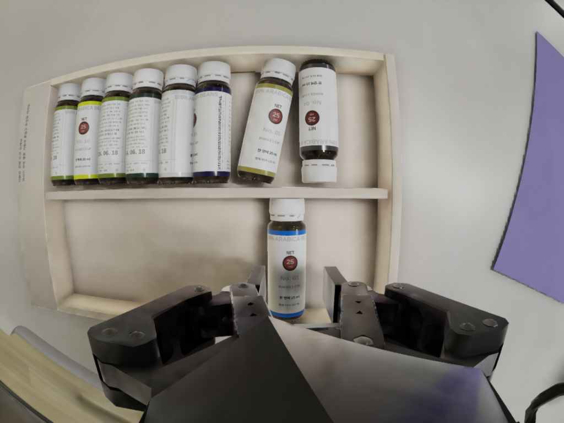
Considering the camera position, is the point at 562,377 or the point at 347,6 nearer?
the point at 347,6

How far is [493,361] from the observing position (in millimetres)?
67

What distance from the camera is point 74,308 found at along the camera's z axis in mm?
171

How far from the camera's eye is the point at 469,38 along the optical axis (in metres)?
0.183

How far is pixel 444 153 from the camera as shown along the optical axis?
0.627 feet

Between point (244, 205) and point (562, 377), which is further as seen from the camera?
point (562, 377)

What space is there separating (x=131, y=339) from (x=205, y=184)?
134 millimetres

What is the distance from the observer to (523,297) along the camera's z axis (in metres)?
0.202

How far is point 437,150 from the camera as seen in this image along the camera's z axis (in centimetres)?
19.1

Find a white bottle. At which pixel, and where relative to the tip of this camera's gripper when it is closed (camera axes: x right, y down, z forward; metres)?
(281, 265), offset (-0.008, -0.010, 0.002)

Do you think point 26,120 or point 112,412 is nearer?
point 26,120

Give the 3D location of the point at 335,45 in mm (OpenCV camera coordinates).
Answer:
(39, -121, 185)

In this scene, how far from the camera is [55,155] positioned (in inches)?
6.40

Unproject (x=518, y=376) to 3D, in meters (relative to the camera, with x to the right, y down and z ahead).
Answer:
(0.266, 0.186, 0.210)

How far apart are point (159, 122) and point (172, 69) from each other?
3.6 centimetres

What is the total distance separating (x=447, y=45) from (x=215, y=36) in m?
0.187

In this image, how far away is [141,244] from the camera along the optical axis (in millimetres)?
193

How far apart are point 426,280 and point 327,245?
0.279 feet
